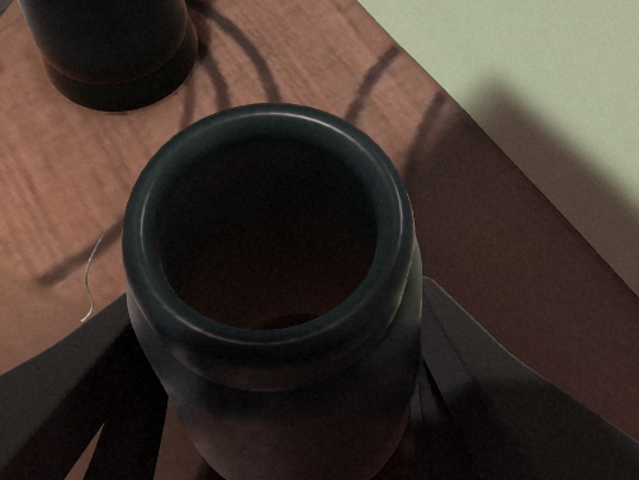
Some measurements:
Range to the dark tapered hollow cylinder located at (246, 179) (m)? 0.083
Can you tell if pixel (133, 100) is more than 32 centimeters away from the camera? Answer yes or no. No.
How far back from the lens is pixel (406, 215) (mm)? 64
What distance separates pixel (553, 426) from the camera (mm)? 66
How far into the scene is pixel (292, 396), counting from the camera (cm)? 6.9
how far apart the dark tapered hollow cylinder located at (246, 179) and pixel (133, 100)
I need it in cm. 12.6
